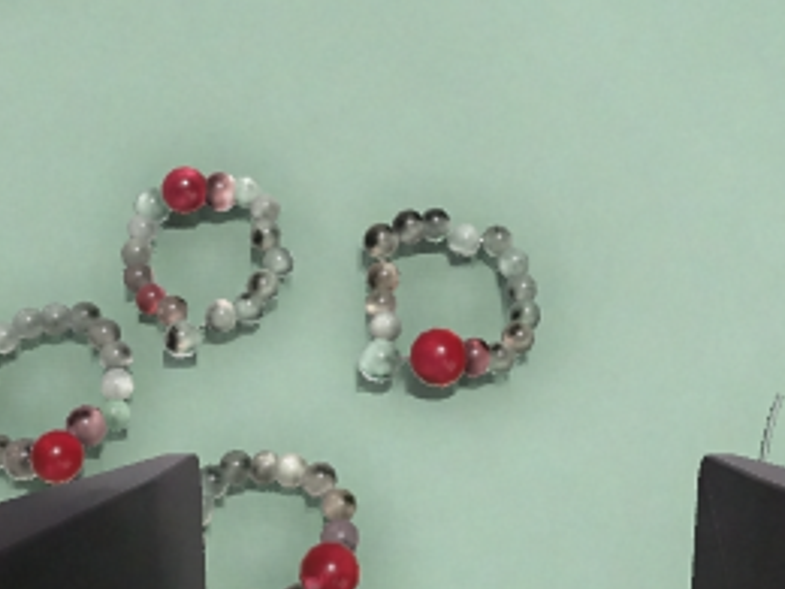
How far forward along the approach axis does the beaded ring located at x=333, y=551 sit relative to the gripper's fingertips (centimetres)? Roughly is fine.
6 centimetres.
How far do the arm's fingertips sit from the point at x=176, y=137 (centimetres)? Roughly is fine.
11 centimetres.
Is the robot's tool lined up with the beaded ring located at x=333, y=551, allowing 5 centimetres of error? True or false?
True.
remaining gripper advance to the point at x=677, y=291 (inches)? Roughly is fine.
4 inches.
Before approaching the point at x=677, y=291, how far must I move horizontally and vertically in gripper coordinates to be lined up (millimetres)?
Right: 36 millimetres / down: 13 millimetres.
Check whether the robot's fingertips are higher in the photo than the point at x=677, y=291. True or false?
False.
